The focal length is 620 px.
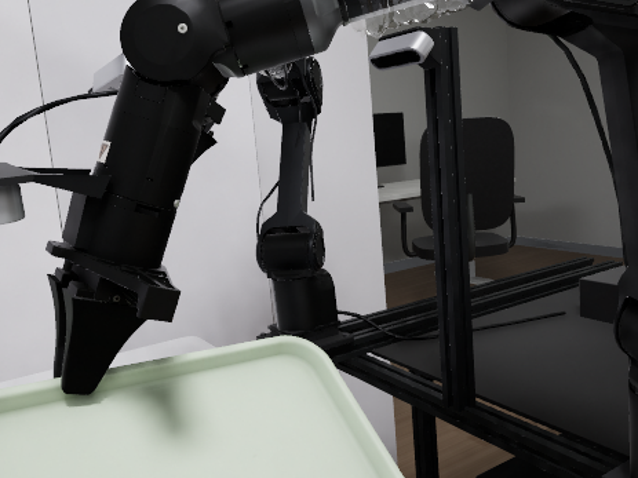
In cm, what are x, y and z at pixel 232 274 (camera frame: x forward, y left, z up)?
(133.7, 18.4, -7.7)

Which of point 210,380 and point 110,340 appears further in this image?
point 210,380

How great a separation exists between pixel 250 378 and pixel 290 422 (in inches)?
1.87

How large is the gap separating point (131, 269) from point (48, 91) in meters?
0.866

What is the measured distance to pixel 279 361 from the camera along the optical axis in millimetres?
510

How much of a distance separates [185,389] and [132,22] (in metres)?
0.253

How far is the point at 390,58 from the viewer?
0.689 metres

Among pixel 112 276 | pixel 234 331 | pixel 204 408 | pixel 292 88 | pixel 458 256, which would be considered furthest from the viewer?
pixel 234 331

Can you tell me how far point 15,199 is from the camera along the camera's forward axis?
367 mm

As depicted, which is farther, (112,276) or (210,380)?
(210,380)

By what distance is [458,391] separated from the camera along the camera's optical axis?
75.7cm

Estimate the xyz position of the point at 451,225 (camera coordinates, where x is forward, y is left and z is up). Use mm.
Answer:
(727, -157, 16)

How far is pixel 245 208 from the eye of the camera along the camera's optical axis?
1342 mm

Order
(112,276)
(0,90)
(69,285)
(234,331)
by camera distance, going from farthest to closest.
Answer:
(234,331)
(0,90)
(69,285)
(112,276)

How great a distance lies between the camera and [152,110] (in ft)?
1.275

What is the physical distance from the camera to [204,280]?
4.284ft

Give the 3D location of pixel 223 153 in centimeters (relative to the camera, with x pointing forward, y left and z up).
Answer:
(130.7, 19.7, 17.8)

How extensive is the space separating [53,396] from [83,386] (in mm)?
19

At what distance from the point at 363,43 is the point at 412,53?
0.972m

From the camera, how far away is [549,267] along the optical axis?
1358mm

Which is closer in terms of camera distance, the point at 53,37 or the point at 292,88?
the point at 292,88

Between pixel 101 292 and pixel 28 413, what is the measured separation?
0.095 meters

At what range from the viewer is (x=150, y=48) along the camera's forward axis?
384 mm
